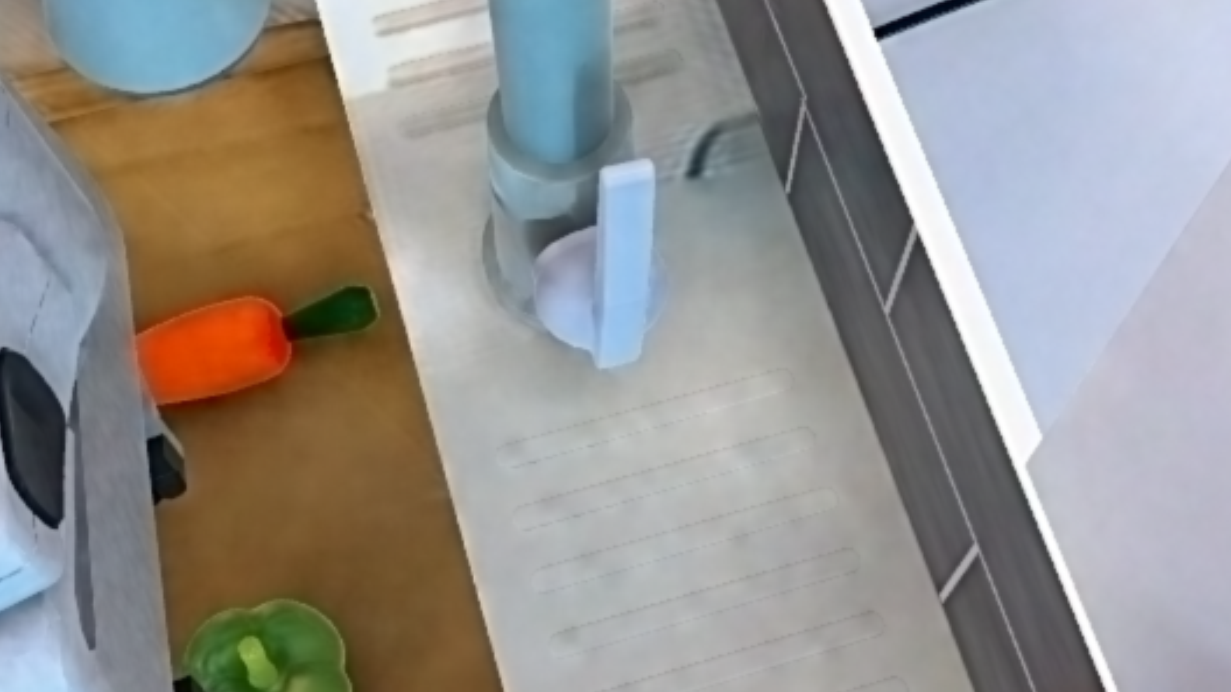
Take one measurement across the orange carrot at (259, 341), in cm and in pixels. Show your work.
True span ≈ 2.7 cm
Edges: (245, 298), (272, 377)
Apparent span = √((272 − 245)² + (377 − 298)²) = 83 px
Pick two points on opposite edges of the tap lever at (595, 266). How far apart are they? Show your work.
True span ≈ 3.3 cm
Edges: (531, 275), (661, 258)
Apparent span = √((661 − 531)² + (275 − 258)²) = 131 px
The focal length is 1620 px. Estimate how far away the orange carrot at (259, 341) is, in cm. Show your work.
Distance = focal length × true span ÷ apparent span = 1620 × 2.7 ÷ 83 = 52.7 cm
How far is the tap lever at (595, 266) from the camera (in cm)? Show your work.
Distance = focal length × true span ÷ apparent span = 1620 × 3.3 ÷ 131 = 40.8 cm
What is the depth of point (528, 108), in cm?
36.9
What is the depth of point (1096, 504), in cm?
30.2
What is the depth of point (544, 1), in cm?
32.9
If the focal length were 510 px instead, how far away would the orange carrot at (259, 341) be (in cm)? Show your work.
Distance = focal length × true span ÷ apparent span = 510 × 2.7 ÷ 83 = 16.6 cm
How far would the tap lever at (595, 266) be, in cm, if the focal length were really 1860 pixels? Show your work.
Distance = focal length × true span ÷ apparent span = 1860 × 3.3 ÷ 131 = 46.9 cm
